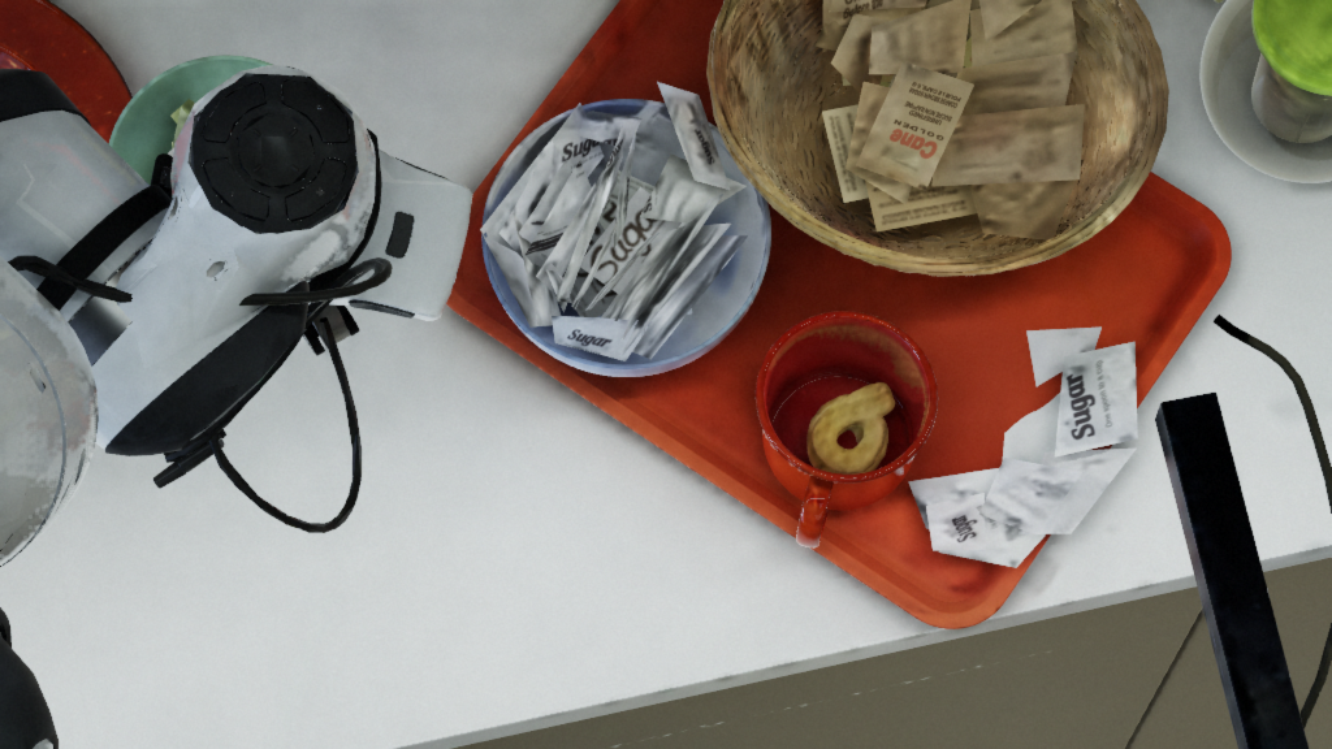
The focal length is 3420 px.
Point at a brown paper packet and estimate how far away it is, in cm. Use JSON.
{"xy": [898, 139], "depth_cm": 179.0}
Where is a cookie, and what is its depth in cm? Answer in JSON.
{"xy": [874, 402], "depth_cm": 178.7}
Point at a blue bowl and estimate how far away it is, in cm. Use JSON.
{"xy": [651, 260], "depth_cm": 176.4}
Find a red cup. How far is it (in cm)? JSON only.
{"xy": [855, 347], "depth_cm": 177.7}
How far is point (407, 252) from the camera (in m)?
1.557
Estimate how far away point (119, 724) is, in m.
1.764
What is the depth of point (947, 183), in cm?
178.6
